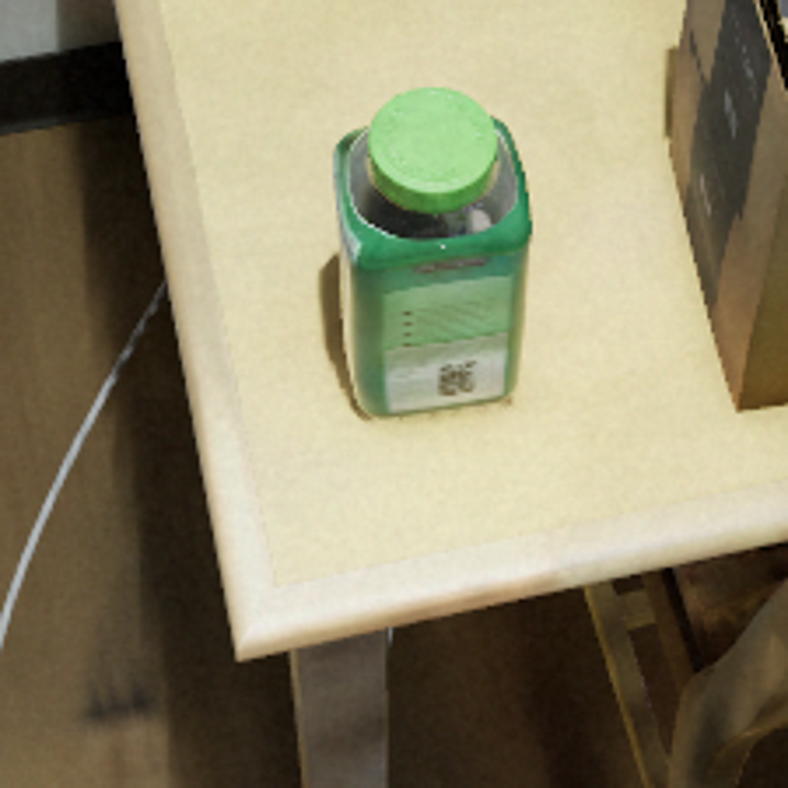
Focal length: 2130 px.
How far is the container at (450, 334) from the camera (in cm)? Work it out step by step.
Real size ~ 8.9 cm
Edges: (340, 276), (528, 261)
Size in pixels = sqrt((528 - 340)**2 + (276 - 261)**2) = 189 px
Distance = focal length * real size / size in pixels = 2130 * 8.9 / 189 = 100.3 cm
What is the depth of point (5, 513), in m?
1.886
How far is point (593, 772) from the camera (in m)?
1.774
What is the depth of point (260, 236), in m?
1.145
